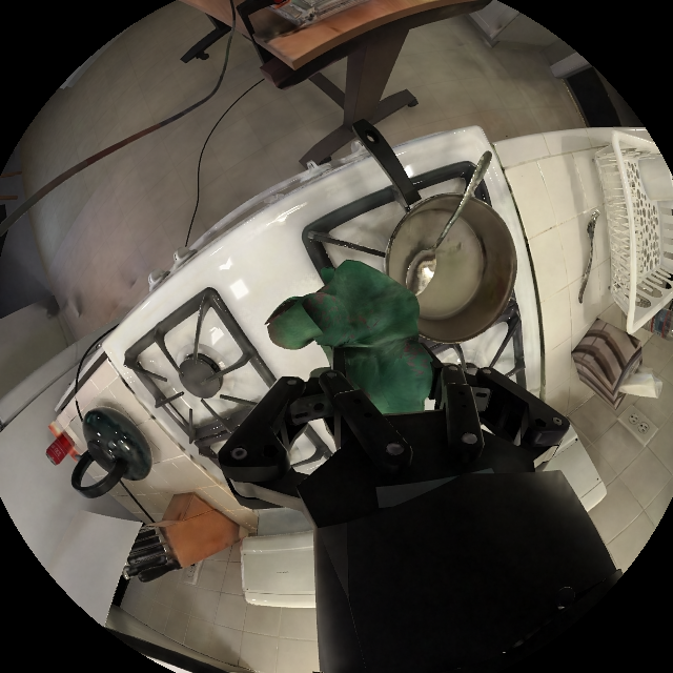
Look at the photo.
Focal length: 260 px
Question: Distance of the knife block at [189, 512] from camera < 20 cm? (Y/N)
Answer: N

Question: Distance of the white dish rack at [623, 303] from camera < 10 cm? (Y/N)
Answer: N

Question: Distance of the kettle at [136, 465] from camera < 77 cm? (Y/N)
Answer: Y

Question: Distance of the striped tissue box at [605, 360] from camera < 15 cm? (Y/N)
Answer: N

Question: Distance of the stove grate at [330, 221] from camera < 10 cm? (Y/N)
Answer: N

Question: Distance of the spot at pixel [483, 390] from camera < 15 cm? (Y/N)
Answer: Y

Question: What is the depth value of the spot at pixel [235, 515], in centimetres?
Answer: 55.7 cm

